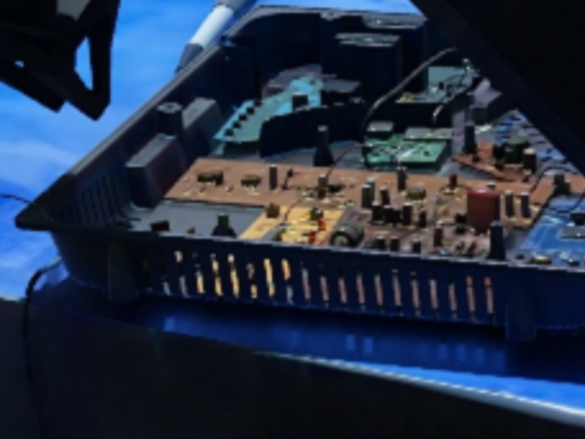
Point x=219, y=352 lies at roughly 1.50 m from the camera.
The distance of point x=434, y=101 from the long brown circuit board at x=250, y=193 is about 0.15 m.
The real-world distance between point x=568, y=293 and point x=175, y=378 is approximately 0.20 m.
From the camera's viewpoint, the closer of point x=345, y=396 and point x=434, y=101 is point x=345, y=396.
The long brown circuit board at x=250, y=193 has a depth from the camera of 1.64 m.
